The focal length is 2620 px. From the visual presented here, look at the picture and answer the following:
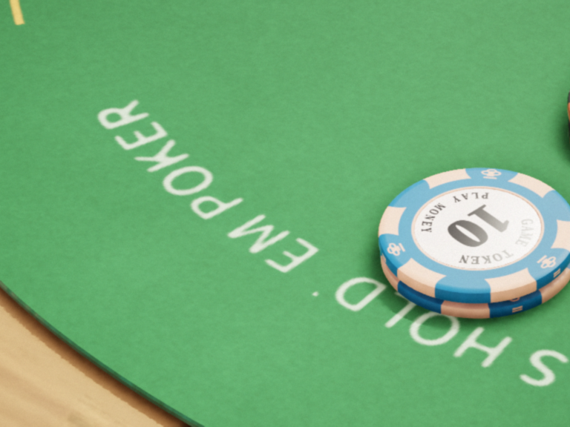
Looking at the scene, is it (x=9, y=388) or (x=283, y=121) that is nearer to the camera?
(x=9, y=388)

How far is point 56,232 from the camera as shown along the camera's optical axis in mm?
541

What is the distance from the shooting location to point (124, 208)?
54.6 cm

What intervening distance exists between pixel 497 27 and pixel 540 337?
10.6 centimetres

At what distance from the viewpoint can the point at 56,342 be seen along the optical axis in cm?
51.8

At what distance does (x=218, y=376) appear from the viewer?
0.503 meters

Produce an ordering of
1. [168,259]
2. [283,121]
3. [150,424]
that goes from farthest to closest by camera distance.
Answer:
[283,121] → [168,259] → [150,424]

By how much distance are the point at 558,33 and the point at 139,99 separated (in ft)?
0.312

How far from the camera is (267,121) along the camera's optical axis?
567mm

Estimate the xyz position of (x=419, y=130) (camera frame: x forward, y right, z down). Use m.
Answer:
(0.561, 0.029, -0.018)

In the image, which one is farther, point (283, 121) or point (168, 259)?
point (283, 121)

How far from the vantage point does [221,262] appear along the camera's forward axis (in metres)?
0.530

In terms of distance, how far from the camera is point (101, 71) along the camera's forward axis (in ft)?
1.920

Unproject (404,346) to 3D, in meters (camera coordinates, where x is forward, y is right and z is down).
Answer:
(0.506, 0.023, 0.026)

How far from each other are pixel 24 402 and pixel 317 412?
5.7cm

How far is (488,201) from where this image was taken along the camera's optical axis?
53.0cm

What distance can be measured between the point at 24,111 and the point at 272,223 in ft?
0.228
